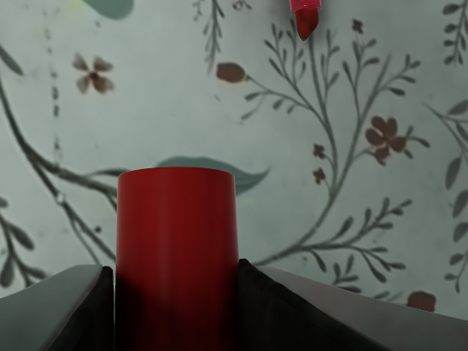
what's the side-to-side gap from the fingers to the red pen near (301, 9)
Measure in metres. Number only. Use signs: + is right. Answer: 0.038
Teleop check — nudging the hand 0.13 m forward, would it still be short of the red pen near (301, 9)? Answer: no
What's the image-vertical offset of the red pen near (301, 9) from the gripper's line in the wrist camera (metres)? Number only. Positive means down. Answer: -0.028
